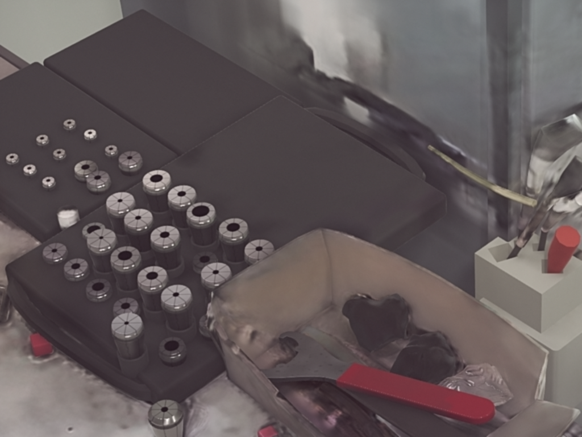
The black rag @ (385, 316) is how far from pixel (365, 193)? In cm, please. Leave out the unit.
=> 21
What's the straight distance from pixel (360, 240) over to the red handled spanner wrench @ (461, 407)? In cm, please. Leave out the unit.
=> 20
For the log: distance between the collet @ (231, 243) and pixel (264, 161)? In cm, please. Leave out the unit.
=> 17
